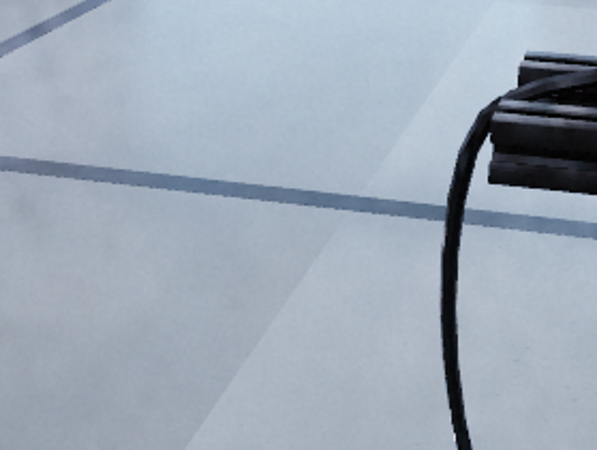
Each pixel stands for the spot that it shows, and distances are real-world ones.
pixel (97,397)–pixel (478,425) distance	0.54 meters
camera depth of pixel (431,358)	1.81 meters
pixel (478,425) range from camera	1.65 meters
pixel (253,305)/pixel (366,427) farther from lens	pixel (253,305)
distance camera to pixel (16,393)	1.75 meters
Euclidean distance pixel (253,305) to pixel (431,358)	0.33 meters
